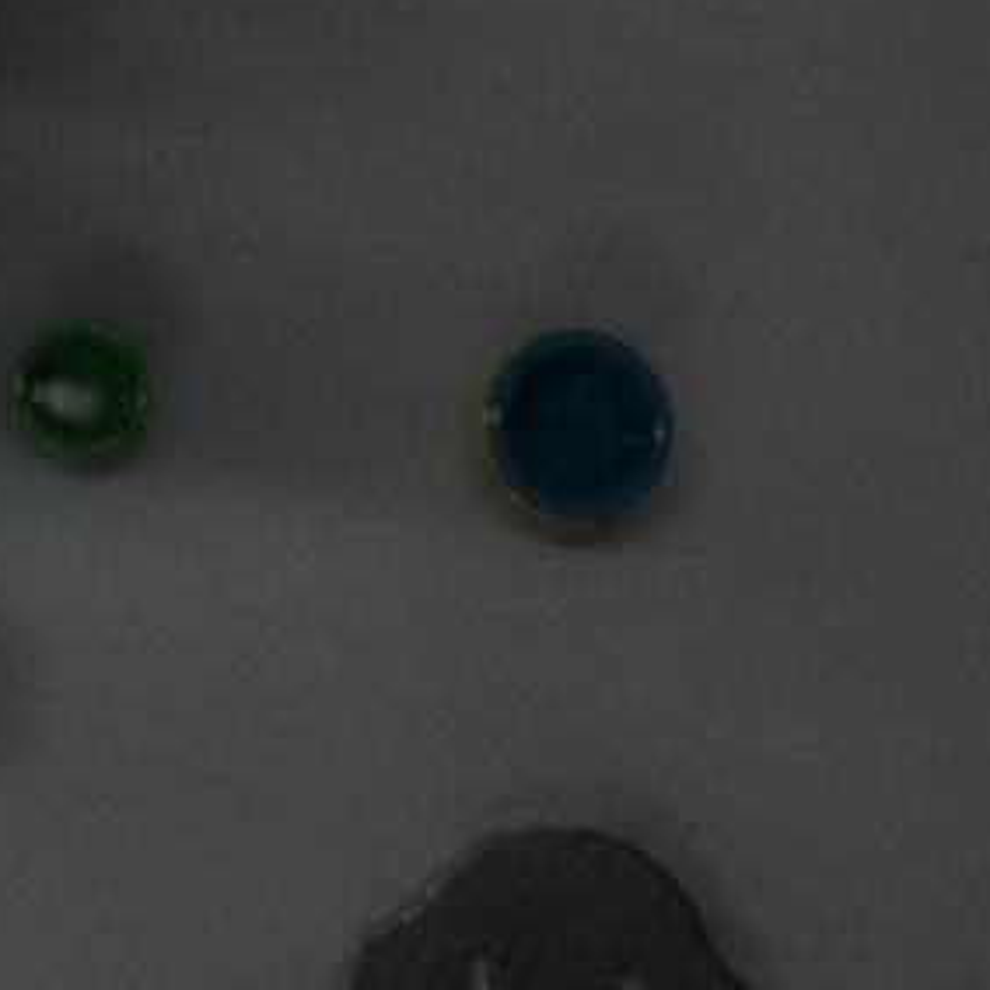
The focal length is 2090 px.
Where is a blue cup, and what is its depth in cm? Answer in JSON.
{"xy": [533, 425], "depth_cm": 91.9}
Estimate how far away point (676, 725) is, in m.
0.941
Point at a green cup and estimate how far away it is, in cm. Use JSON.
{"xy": [47, 379], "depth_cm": 87.6}
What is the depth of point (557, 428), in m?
0.921
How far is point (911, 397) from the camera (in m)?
0.981
